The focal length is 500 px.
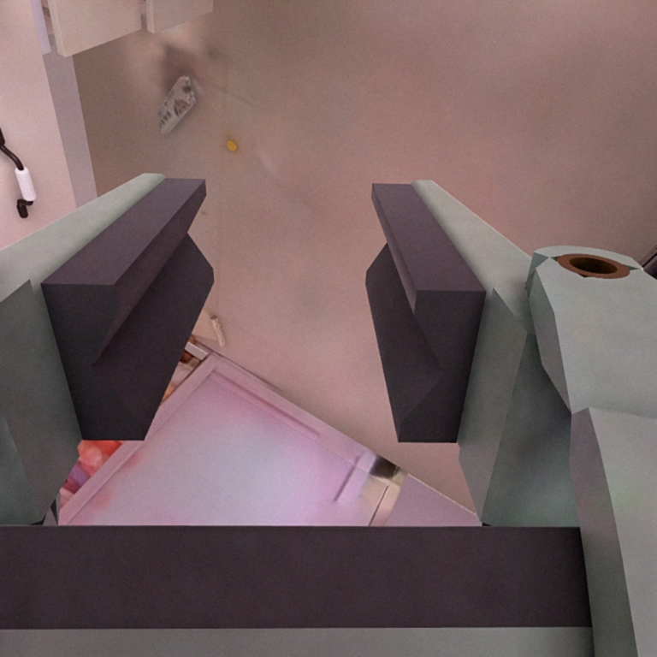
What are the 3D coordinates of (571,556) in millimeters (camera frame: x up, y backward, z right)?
(-11, -24, 12)

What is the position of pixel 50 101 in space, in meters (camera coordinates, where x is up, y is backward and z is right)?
(0.235, -0.518, -0.288)

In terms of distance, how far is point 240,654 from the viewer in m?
0.02

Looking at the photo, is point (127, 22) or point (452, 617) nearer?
point (452, 617)

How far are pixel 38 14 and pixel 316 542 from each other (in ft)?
2.87

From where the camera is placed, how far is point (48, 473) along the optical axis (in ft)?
0.18

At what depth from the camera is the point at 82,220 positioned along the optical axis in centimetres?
6.8

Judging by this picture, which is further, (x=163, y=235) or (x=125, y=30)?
(x=125, y=30)

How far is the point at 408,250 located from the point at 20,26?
551 millimetres

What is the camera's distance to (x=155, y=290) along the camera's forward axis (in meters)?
0.08

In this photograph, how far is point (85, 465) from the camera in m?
1.64

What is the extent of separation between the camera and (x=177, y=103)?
1.16 metres

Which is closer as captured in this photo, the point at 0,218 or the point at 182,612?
the point at 182,612

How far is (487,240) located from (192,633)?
5.7 centimetres

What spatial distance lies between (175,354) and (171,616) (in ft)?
0.19

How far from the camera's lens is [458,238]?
6.7 centimetres

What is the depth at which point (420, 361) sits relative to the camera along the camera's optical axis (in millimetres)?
65
